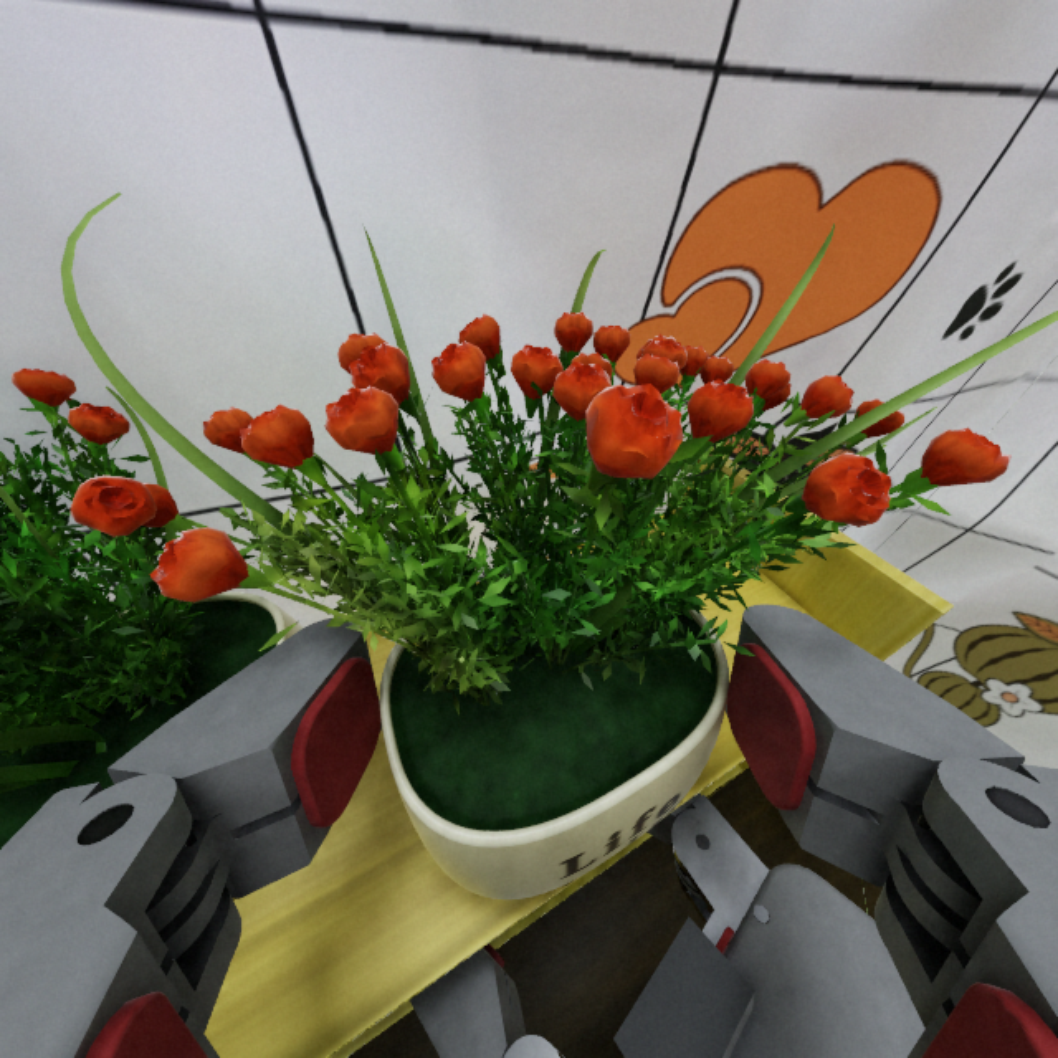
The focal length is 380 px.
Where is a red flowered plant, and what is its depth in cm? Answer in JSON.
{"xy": [483, 718], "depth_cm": 10.8}
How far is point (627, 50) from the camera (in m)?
0.100
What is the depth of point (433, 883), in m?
0.133
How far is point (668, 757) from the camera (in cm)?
9.8
